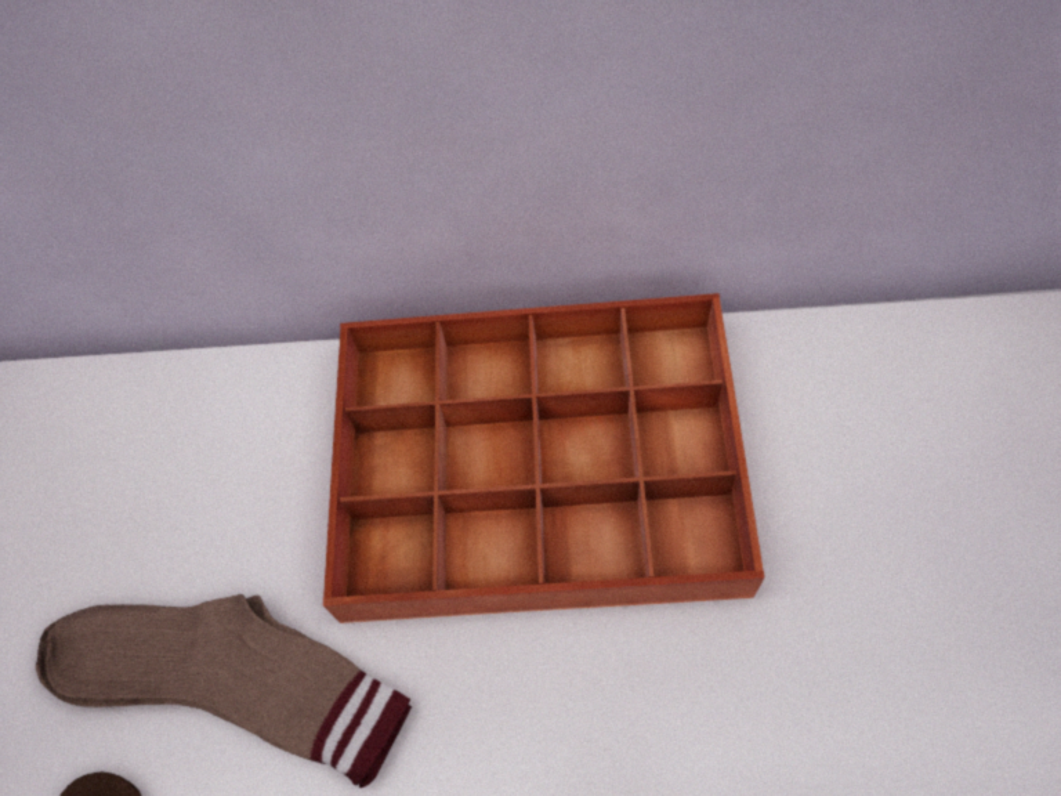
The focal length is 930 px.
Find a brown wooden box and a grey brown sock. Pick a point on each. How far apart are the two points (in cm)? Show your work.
Brown wooden box: at (618, 406), depth: about 81.6 cm
Grey brown sock: at (73, 662), depth: about 75.6 cm
Difference in the image plane: about 49.3 cm
Depth difference = 81.6 - 75.6 = 6.0 cm
Total distance = sqrt(difference in the image plane^2 + depth difference^2) = sqrt(49.3^2 + 6.0^2) = 49.7 cm
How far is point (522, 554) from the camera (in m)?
0.775
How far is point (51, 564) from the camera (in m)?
0.811
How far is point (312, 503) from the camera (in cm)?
82.1
